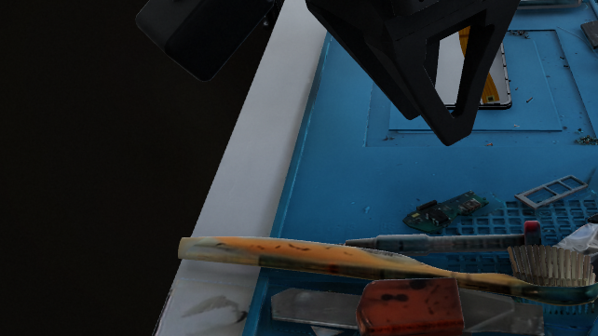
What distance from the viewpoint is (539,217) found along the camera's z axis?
1.376 feet

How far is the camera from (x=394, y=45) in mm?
318

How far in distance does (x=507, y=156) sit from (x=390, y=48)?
18.2 centimetres

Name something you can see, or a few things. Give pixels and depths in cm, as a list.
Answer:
- metal flat spudger (295,300): 37.3 cm
- toothbrush (565,274): 35.9 cm
- small green circuit board (434,212): 42.5 cm

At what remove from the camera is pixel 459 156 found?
0.480 meters

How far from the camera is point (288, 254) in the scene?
1.283 ft

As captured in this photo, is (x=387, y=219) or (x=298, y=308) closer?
(x=298, y=308)

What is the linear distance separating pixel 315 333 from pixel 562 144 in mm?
213

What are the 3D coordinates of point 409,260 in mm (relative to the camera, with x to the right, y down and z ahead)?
(50, 42, 377)

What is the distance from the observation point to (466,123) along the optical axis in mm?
376

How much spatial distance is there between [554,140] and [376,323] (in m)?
0.210

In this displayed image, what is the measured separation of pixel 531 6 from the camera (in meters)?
0.675

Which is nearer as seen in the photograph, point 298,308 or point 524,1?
point 298,308

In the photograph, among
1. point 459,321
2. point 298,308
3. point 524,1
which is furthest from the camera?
point 524,1

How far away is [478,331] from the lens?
13.25 inches

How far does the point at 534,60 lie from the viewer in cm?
59.3

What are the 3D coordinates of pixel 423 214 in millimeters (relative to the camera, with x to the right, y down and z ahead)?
(64, 24, 427)

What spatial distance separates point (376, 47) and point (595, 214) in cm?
16.3
